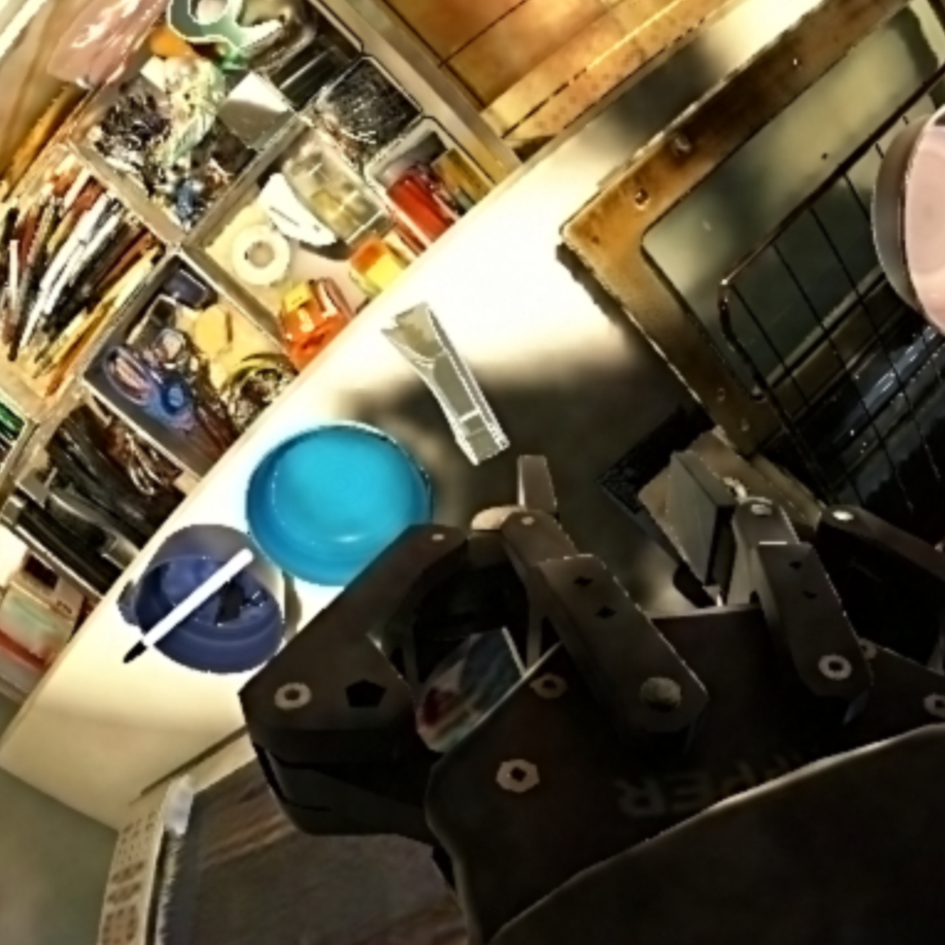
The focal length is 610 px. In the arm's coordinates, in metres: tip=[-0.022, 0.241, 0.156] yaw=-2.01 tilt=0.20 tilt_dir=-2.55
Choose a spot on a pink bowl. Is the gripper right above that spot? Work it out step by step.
Pink bowl: pixel (928, 186)
Where the gripper would land: (473, 304)
Gap right in the picture ≈ 0.211 m
Gap up in the picture ≈ 0.094 m
Picture right, in the arm's axes = (cos(yaw), sin(yaw)) = (cos(-2.01), sin(-2.01)) = (-0.425, -0.905)
Picture up, in the arm's axes = (-sin(yaw), cos(yaw)) = (0.905, -0.425)
Move = gap right * picture right + gap up * picture up = 0.211 * (-0.425, -0.905) + 0.094 * (0.905, -0.425) = (-0.005, -0.231) m
Goal = tip + move = (-0.022, 0.241) + (-0.005, -0.231) = (-0.027, 0.010) m
Distance to move = sqrt((-0.005)^2 + (-0.231)^2) = 0.231 m
Lined up (within 0.02 m)? 0.231 >= 0.02, so no
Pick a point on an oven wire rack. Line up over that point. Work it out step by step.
Oven wire rack: pixel (745, 263)
Where the gripper would land: (473, 304)
Gap right in the picture ≈ 0.097 m
Gap up in the picture ≈ 0.047 m
Picture right, in the arm's axes = (cos(yaw), sin(yaw)) = (cos(-2.01), sin(-2.01)) = (-0.425, -0.905)
Picture up, in the arm's axes = (-sin(yaw), cos(yaw)) = (0.905, -0.425)
Move = gap right * picture right + gap up * picture up = 0.097 * (-0.425, -0.905) + 0.047 * (0.905, -0.425) = (0.001, -0.108) m
Goal = tip + move = (-0.022, 0.241) + (0.001, -0.108) = (-0.021, 0.133) m
Distance to move = sqrt(0.001^2 + (-0.108)^2) = 0.108 m
Lined up before the move (within 0.02 m)? 0.108 >= 0.02, so no
